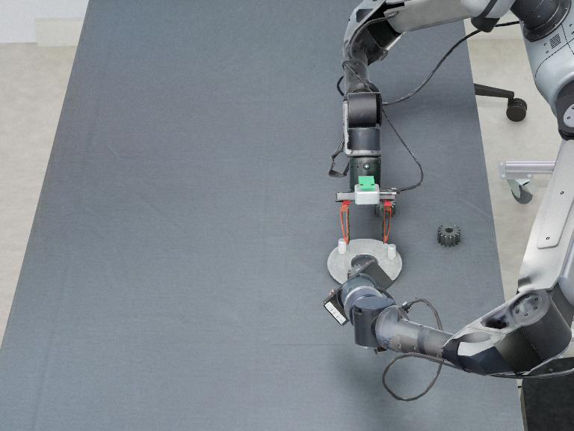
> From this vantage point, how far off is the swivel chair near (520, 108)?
13.9 feet.
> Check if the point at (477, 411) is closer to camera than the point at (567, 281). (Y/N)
N
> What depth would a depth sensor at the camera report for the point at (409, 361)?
Around 7.4 feet.
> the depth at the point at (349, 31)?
Somewhere near 8.3 feet.
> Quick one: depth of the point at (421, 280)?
Roughly 7.9 feet from the viewpoint.
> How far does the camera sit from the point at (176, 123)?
Close to 9.2 feet.
